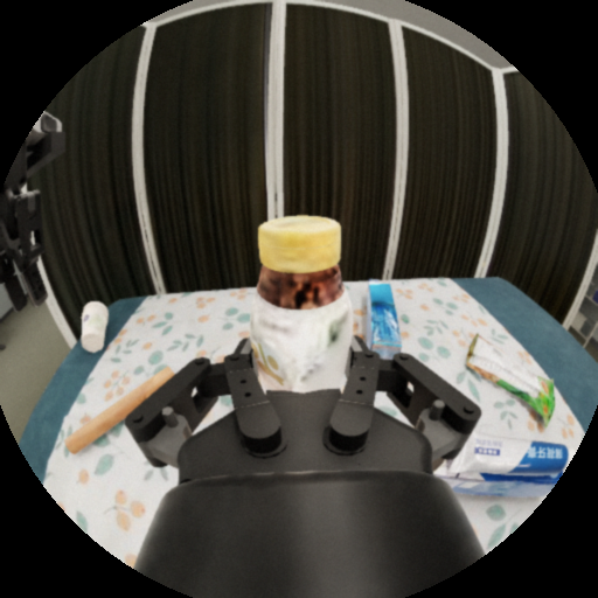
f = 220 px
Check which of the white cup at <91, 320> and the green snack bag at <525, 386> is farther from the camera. Looks like the white cup.
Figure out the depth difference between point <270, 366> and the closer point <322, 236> The gap is 1 inch.
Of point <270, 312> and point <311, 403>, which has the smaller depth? Should be point <311, 403>.
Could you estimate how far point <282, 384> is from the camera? Its depth is about 5 inches.
